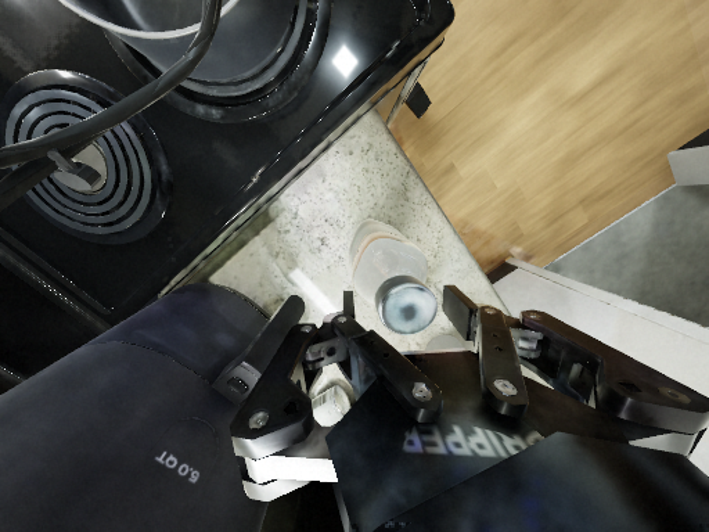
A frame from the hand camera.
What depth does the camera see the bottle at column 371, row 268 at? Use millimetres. 181mm.
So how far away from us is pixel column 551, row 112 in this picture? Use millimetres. Roughly 1063mm.
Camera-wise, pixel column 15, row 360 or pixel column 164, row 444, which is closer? Pixel column 164, row 444, by the look of it.
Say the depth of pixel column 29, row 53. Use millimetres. It's about 228mm away.
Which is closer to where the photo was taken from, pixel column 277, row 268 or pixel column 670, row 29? Pixel column 277, row 268, I think.
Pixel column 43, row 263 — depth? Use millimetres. Depth: 283mm.
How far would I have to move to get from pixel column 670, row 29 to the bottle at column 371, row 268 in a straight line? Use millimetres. 1888mm
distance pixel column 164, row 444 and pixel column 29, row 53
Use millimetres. Approximately 401mm.
